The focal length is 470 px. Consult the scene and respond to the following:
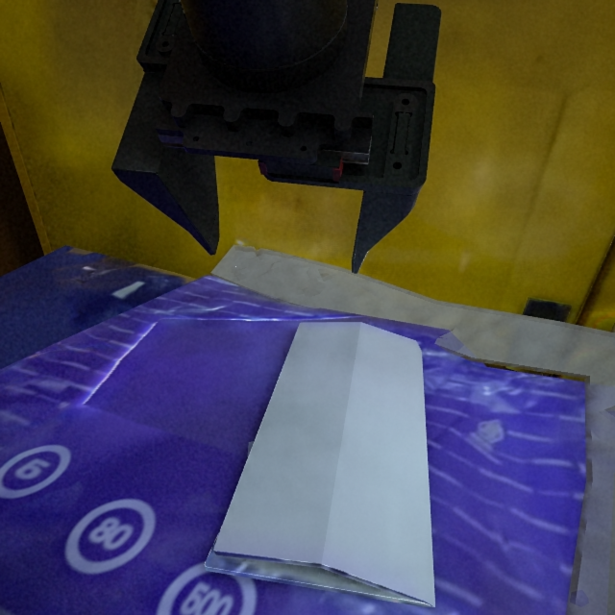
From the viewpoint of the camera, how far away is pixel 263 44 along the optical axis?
0.150 metres

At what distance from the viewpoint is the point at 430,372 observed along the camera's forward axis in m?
0.348

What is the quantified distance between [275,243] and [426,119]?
334 millimetres

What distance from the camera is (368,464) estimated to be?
25.2cm

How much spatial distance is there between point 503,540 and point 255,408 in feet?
0.525

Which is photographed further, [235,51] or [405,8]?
[405,8]

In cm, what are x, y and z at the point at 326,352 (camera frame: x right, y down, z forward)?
(1.4, 3.3, 34.4)

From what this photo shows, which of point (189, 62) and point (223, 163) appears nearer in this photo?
point (189, 62)

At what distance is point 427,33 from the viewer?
20.3 centimetres

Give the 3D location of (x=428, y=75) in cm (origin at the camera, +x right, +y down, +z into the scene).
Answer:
(5.0, -9.7, 19.6)

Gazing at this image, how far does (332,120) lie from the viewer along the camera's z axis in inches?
6.56

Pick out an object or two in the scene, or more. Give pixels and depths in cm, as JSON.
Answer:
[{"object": "pale grey paper sheet", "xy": [291, 520], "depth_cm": 22.0}]

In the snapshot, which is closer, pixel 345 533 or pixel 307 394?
pixel 345 533

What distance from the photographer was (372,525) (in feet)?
0.726

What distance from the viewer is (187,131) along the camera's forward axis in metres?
0.173

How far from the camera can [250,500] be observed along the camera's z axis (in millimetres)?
234

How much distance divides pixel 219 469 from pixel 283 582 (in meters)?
0.076

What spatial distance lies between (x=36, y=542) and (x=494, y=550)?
0.222 meters
